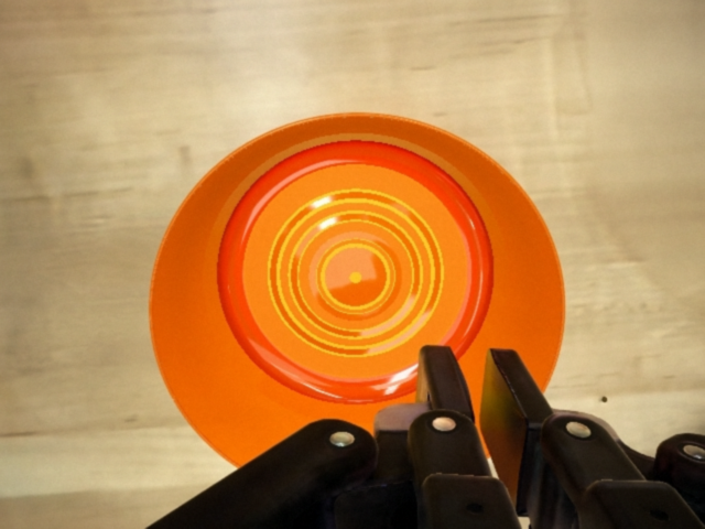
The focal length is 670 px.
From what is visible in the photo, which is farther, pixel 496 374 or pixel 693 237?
pixel 693 237

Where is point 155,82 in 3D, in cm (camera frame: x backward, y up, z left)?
(-22.1, 6.0, 6.5)

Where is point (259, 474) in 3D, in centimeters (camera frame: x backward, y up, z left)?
(-10.1, -3.2, 1.4)

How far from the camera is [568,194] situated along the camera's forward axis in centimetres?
23.3

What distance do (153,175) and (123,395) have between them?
85 mm

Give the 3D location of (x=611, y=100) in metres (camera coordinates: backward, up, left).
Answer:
(-0.224, 0.054, -0.086)

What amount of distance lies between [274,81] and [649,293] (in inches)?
6.00

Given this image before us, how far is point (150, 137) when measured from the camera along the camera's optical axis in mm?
226

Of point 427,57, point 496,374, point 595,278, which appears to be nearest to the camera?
point 496,374

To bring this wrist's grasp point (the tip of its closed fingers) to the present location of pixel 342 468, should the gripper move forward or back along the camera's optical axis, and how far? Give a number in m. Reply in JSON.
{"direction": "back", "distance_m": 0.059}

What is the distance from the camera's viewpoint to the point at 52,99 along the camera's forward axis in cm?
22.2

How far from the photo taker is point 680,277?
0.793 ft

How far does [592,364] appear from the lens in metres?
0.251

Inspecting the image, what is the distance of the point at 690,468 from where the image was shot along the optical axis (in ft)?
0.362

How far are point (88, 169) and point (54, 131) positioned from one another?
16 mm

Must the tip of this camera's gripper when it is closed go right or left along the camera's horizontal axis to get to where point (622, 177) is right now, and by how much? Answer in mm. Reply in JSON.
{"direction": "right", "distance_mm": 66}

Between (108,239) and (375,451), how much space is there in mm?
158

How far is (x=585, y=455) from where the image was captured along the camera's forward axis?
4.39 inches

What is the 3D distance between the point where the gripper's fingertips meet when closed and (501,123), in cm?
10.0

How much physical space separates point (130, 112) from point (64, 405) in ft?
0.372

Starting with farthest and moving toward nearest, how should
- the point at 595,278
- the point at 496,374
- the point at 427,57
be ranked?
the point at 595,278 → the point at 427,57 → the point at 496,374

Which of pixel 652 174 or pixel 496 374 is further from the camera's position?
pixel 652 174

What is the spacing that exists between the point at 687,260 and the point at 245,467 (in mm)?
196

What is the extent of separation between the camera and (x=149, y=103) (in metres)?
0.223

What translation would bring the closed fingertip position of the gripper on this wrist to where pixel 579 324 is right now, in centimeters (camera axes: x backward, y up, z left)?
(-8.1, 0.7, -5.6)

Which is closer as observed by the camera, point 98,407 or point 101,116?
point 101,116

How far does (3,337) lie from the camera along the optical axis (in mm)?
246
